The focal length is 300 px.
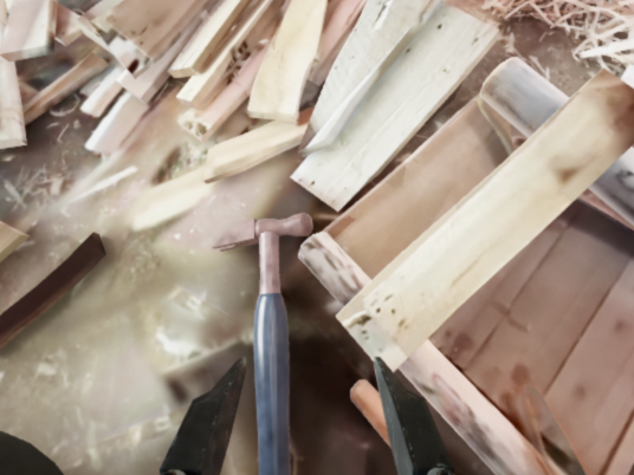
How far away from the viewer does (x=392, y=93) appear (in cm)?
31.7

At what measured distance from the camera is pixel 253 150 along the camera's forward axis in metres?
0.36

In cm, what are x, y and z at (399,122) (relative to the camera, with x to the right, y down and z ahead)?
(8.7, -12.4, 31.4)

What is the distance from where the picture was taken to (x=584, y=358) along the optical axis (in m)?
0.25

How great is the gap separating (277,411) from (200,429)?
0.19 metres

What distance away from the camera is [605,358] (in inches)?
9.88

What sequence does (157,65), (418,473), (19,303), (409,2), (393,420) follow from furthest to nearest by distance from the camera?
(157,65) > (19,303) > (409,2) > (393,420) > (418,473)

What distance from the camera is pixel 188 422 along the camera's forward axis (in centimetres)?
10.9

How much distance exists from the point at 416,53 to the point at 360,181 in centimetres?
14.8

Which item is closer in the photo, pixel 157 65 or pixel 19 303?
pixel 19 303

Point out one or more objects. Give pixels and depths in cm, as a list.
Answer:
- pale board (387,114): 31.8 cm
- light wooden plank (476,255): 24.0 cm

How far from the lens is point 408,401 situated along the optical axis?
0.12 m

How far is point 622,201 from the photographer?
0.868ft

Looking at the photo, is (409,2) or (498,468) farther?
(409,2)

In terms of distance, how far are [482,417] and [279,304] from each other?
186mm

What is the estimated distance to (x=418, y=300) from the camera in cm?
24.0

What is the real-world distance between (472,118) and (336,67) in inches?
6.21

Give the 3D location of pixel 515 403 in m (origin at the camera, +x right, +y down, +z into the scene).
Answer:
(0.159, 0.132, 0.251)
